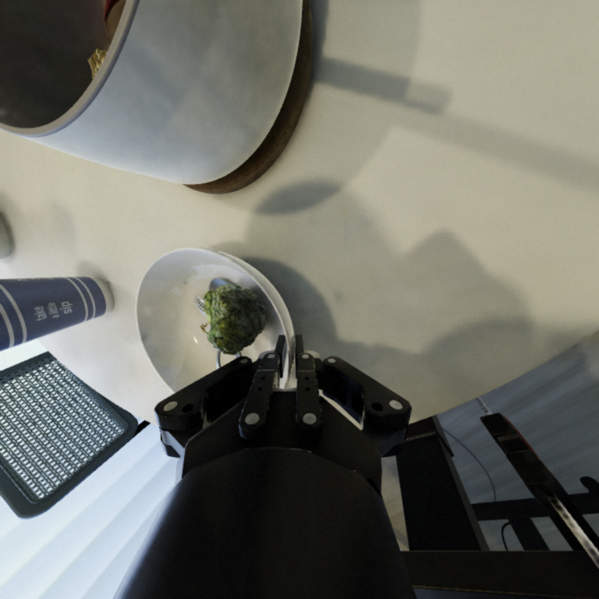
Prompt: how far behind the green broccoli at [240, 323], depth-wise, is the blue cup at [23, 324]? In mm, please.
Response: 50 millimeters

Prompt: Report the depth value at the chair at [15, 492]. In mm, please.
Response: 498 millimeters

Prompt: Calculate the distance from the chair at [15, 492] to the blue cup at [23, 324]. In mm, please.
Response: 690 millimeters

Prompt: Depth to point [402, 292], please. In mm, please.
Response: 171 millimeters

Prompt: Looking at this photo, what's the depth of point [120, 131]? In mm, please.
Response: 94 millimeters

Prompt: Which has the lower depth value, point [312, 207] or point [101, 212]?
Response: point [312, 207]

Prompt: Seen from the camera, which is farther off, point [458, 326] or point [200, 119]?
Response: point [458, 326]

